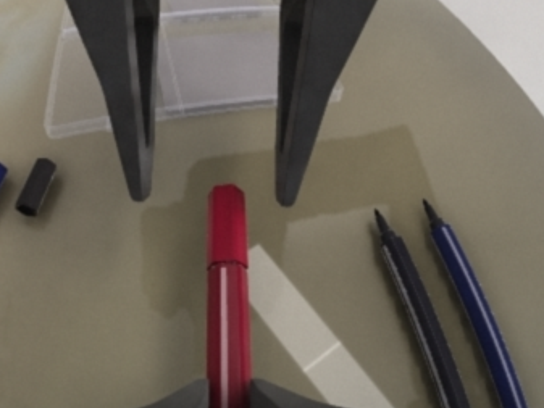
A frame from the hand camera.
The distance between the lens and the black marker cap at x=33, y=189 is 14.4 centimetres.
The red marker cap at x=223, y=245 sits 10.4 centimetres from the camera.
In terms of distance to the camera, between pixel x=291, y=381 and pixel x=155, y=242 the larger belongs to pixel x=155, y=242.
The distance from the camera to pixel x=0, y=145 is 17.0 centimetres.
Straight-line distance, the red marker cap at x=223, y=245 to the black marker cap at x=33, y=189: 9.8 centimetres.
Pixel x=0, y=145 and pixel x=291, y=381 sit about 18.1 centimetres from each other.
